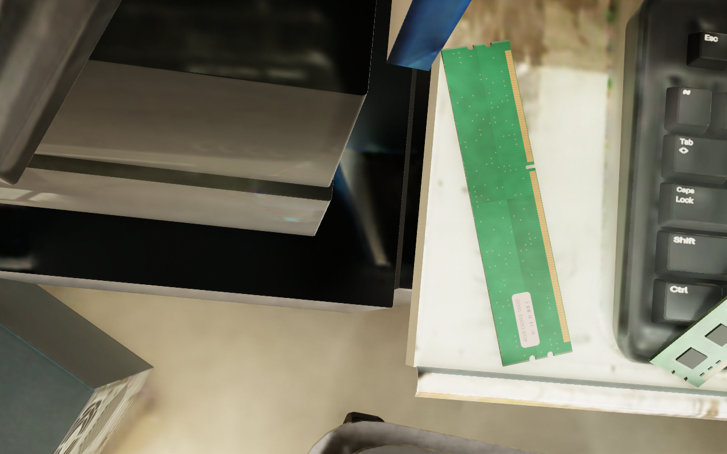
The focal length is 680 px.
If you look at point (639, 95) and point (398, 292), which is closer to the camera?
point (639, 95)

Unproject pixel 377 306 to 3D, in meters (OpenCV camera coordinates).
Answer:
(0.013, 0.076, 0.648)

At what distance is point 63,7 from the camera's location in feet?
0.805

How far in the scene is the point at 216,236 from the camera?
2.076 ft

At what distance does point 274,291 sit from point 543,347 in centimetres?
38.7

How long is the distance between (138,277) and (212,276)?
66 mm

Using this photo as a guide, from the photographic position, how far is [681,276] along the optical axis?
275 mm

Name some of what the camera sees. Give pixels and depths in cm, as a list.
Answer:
- green ram module (491, 181): 28.2 cm

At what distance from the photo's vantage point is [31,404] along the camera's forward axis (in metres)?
0.604

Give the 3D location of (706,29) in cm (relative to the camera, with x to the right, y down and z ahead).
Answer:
(14.1, -8.1, 28.1)

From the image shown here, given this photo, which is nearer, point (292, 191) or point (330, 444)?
point (292, 191)

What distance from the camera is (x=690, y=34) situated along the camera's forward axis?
279mm

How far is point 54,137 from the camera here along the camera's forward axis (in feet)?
1.293

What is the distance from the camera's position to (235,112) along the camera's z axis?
31.7cm

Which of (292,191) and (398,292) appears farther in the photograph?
(398,292)

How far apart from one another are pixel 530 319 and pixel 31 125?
20.4 centimetres

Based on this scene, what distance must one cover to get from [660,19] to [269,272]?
0.432 m

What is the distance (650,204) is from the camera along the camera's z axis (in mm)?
275
